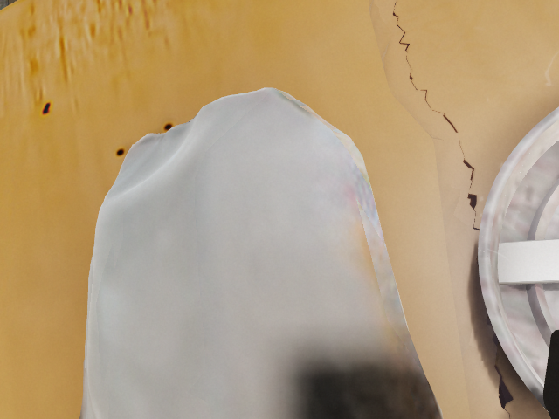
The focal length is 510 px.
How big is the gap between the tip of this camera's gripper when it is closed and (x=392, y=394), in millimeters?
29

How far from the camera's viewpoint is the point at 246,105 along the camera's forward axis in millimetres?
85

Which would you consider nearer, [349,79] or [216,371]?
[216,371]

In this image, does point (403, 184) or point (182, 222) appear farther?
point (403, 184)

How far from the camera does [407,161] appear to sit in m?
0.16

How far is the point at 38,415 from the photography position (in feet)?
0.56

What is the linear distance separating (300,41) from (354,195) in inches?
5.18

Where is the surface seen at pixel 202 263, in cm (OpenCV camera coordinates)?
(-1.1, 0.8, 7.2)

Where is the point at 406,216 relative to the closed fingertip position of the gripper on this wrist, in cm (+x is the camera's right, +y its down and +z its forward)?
(4.1, -2.5, 6.3)

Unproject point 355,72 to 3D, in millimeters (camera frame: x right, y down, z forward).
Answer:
(26, -48, 178)

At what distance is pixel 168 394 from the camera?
72mm

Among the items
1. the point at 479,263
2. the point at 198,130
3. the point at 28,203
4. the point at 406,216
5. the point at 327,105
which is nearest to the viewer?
the point at 198,130

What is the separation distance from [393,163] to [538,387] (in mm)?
76

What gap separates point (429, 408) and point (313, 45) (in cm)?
15.0

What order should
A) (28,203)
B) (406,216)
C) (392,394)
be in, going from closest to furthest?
(392,394) < (406,216) < (28,203)

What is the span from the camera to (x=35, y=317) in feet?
0.61

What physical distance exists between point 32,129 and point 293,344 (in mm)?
196

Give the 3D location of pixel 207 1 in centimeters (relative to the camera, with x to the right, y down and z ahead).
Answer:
(-3.1, -8.8, 21.6)

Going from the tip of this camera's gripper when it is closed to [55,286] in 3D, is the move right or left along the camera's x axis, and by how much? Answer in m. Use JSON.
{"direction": "left", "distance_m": 0.079}

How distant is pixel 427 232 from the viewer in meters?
0.15

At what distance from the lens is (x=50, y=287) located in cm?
18.7

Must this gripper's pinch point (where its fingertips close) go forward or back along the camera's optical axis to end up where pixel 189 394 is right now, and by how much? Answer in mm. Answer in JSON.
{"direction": "back", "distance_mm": 20}

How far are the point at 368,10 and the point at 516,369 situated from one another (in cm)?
13.3

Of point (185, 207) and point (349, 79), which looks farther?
point (349, 79)

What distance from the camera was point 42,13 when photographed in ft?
0.82

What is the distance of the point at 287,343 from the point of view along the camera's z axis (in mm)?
69

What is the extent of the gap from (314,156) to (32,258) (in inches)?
6.19
